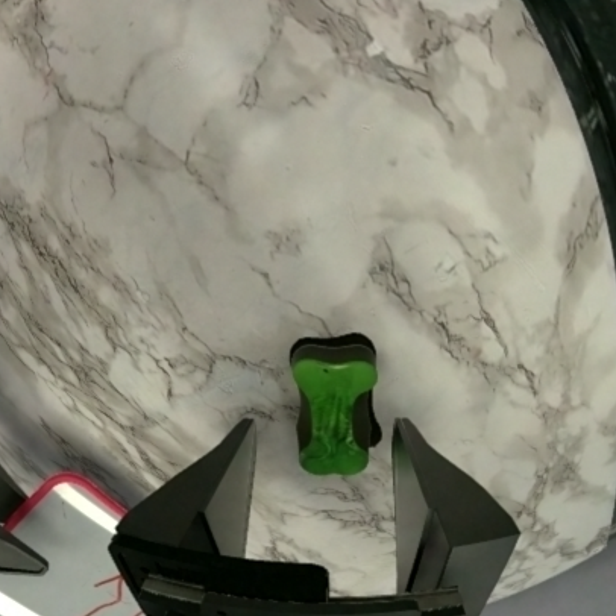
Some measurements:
Q1. Where does the spot at pixel column 305, row 521 sit laterally compared with the fingertips?
A1. left by 15 millimetres

Q2. lateral delta fingertips to the spot at pixel column 336, row 269
A2. right by 6 millimetres

Q3. What forward distance along the gripper's axis separates the fingertips from the spot at pixel column 336, row 269?
(A) 25 millimetres
(B) 12 millimetres
A3. (B)

